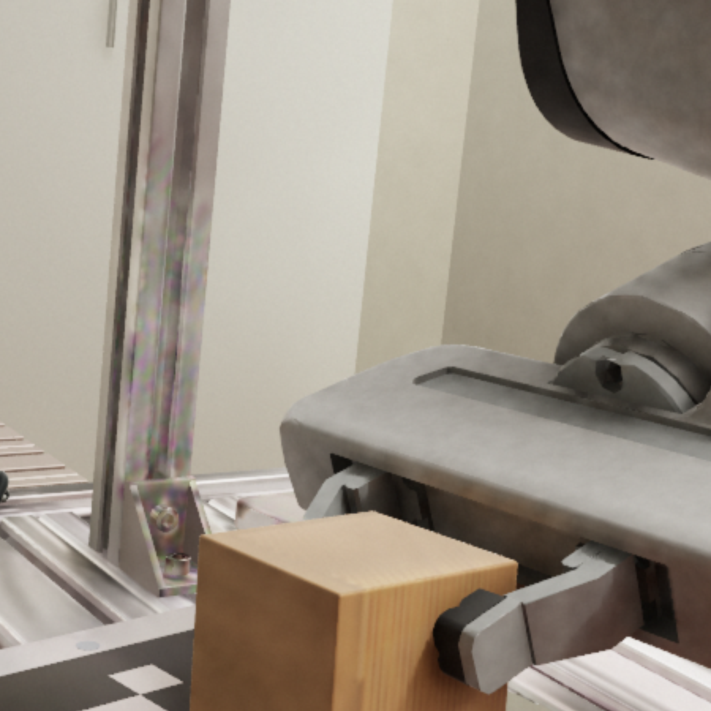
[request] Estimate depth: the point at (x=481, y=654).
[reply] 354 millimeters
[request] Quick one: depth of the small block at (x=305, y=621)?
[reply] 351 millimeters
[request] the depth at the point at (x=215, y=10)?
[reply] 548 millimeters
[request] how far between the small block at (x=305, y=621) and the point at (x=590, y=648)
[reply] 72 millimeters
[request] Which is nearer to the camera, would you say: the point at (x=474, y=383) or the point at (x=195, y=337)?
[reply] the point at (x=474, y=383)
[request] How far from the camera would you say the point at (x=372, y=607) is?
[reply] 348 millimeters
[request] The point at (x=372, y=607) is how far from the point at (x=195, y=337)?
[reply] 243 millimeters
